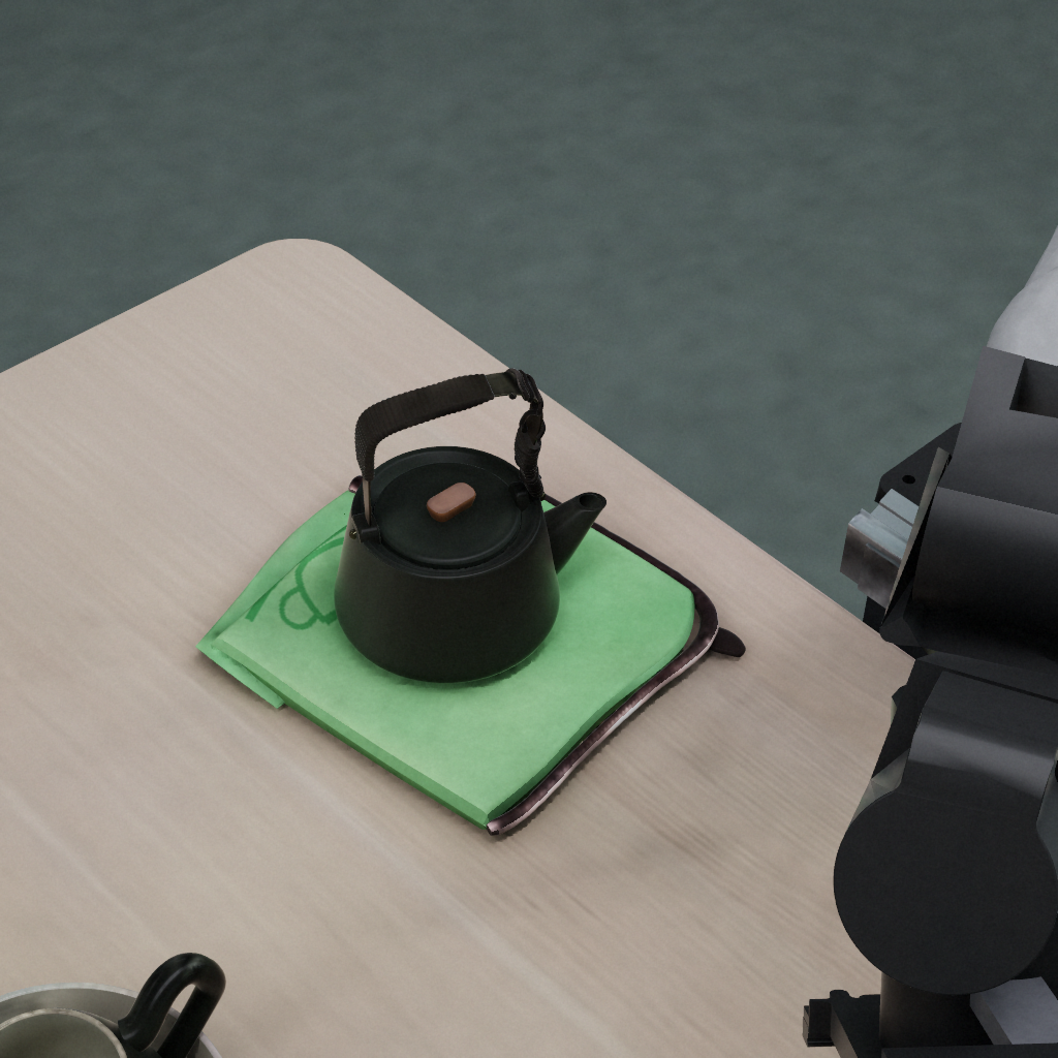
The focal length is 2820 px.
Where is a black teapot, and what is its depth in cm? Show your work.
Position in the image: (488, 612)
Opposite edges: (350, 509), (582, 540)
Size in pixels = sqrt((582 - 350)**2 + (540 - 509)**2) = 234 px
Physical size ~ 9.9 cm
Depth = focal length * physical size / size in pixels = 2820 * 9.9 / 234 = 119.3 cm
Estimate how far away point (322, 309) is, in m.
1.37
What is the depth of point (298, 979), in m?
1.07
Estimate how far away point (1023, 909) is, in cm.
70.9
